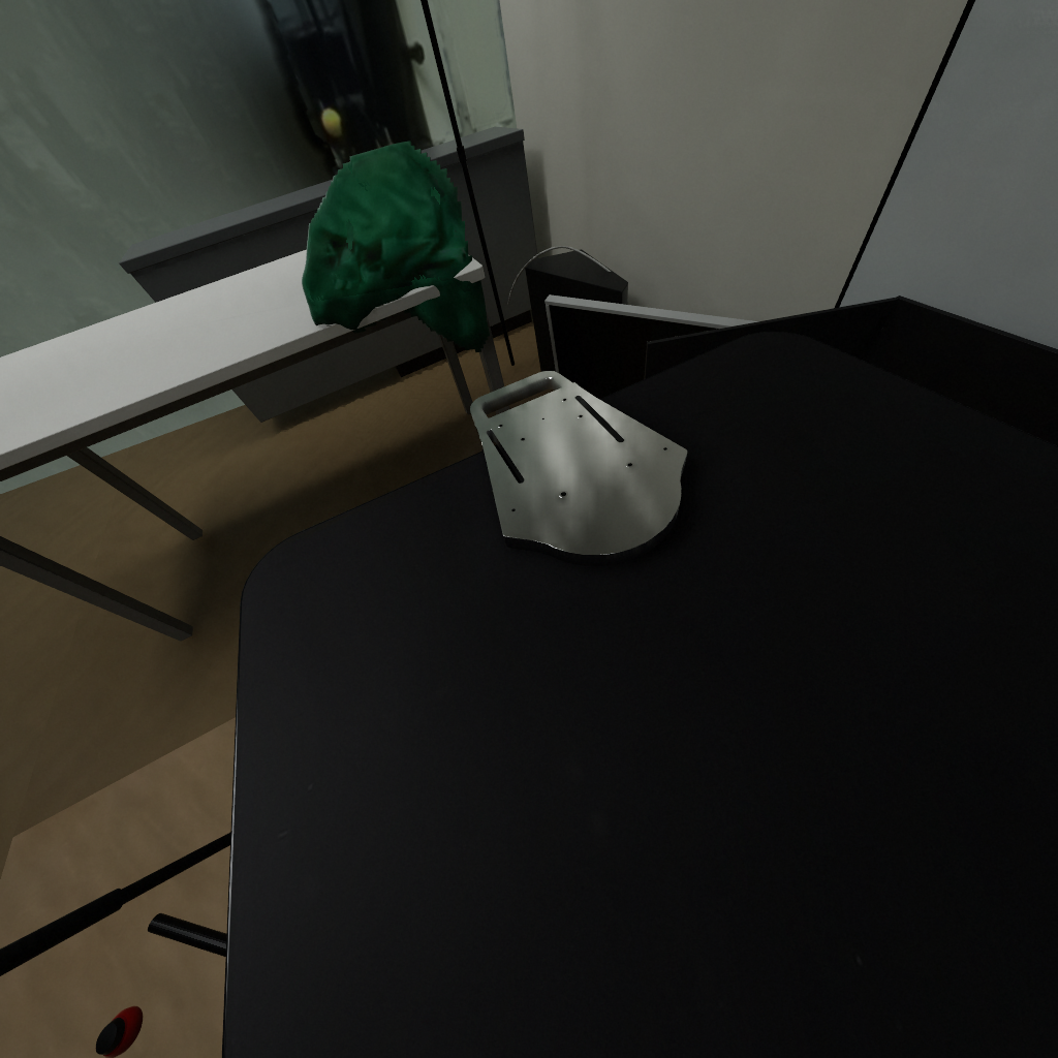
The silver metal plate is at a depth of 377 millimetres.
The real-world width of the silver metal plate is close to 183 millimetres.
